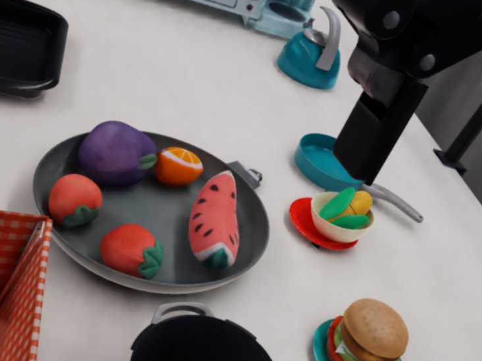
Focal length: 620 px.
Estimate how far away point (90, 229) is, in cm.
62.7
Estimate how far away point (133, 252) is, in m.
0.566
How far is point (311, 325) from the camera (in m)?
0.646
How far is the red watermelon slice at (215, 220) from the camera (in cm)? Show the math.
Physical size: about 5.1 cm
Edge pixels: (188, 222), (237, 219)
Apparent size = sqrt((237 - 188)^2 + (222 - 219)^2) = 49 px
Distance = focal length * physical size / apparent size = 620 * 5.1 / 49 = 64.5 cm
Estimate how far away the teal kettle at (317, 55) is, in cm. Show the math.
Physical size: about 12.0 cm
Edge pixels: (295, 80), (340, 31)
Apparent size = sqrt((340 - 295)^2 + (80 - 31)^2) = 67 px
Distance = focal length * physical size / apparent size = 620 * 12.0 / 67 = 111.0 cm
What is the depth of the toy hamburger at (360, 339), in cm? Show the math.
Physical size: about 7.4 cm
Edge pixels: (330, 326), (400, 356)
Apparent size = sqrt((400 - 330)^2 + (356 - 326)^2) = 76 px
Distance = focal length * physical size / apparent size = 620 * 7.4 / 76 = 60.4 cm
